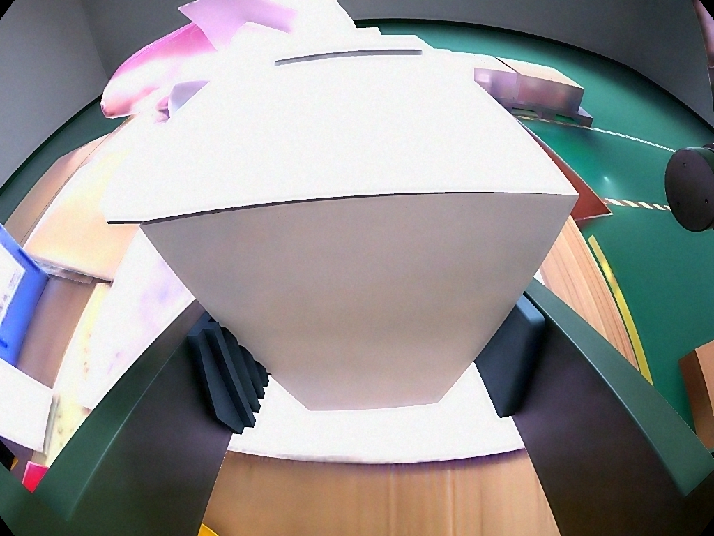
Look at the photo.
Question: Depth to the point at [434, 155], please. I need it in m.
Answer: About 0.030 m.

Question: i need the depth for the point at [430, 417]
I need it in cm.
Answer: About 12.6 cm.

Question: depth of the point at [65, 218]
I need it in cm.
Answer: About 26.6 cm.

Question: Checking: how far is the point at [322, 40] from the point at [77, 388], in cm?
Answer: About 25.2 cm.

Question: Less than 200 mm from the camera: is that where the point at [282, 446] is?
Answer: Yes.

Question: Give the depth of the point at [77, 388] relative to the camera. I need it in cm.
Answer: About 13.3 cm.

